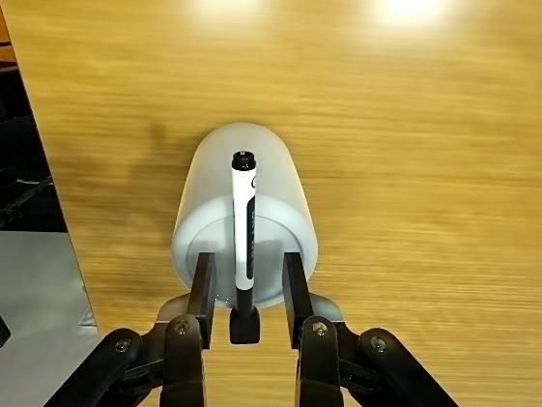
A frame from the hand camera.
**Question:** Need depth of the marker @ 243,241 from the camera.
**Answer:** The distance from the camera to the marker @ 243,241 comes out to 0.138 m.

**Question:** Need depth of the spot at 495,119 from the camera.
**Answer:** The distance from the camera to the spot at 495,119 comes out to 0.260 m.

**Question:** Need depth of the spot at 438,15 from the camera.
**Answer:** The distance from the camera to the spot at 438,15 comes out to 0.214 m.

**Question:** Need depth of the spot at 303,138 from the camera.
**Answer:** The distance from the camera to the spot at 303,138 comes out to 0.252 m.

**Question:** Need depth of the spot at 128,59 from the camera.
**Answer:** The distance from the camera to the spot at 128,59 comes out to 0.206 m.

